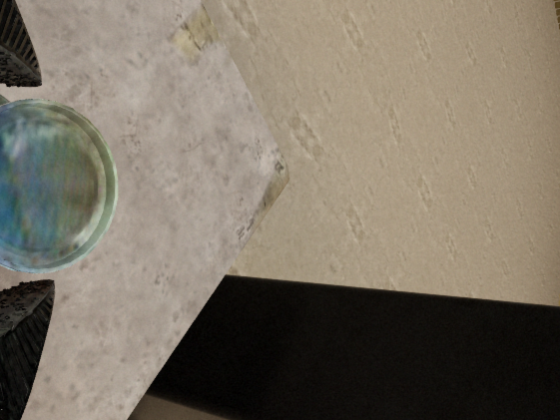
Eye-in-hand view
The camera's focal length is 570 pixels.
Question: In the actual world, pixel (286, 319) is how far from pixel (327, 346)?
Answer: 0.057 meters

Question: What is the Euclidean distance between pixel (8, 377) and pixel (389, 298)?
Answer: 0.392 meters

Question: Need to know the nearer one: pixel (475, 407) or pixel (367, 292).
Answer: Pixel (475, 407)

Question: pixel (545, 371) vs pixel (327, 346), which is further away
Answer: Pixel (327, 346)

